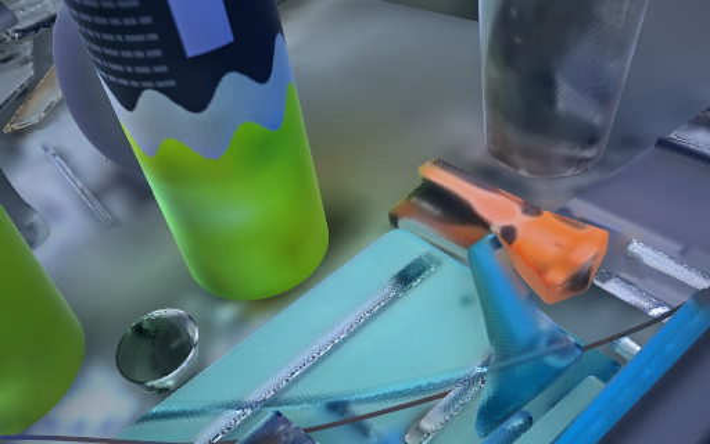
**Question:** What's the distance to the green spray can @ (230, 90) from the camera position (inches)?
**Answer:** 7.7in

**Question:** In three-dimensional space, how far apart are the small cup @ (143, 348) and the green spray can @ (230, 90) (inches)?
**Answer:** 4.4in

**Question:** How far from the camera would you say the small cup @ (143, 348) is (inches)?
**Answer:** 9.8in

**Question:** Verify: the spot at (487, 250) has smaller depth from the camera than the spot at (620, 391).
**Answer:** No

